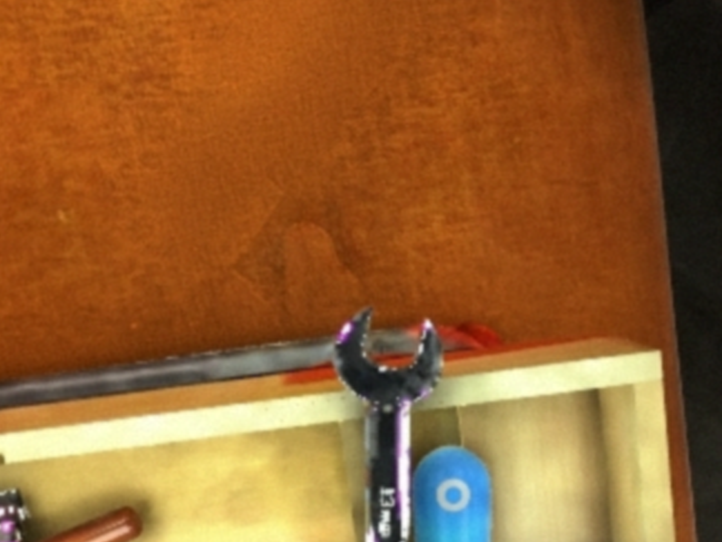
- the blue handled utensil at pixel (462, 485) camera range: 18.8 cm
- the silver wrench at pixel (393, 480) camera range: 15.9 cm
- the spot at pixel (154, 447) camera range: 20.9 cm
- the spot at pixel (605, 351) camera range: 17.9 cm
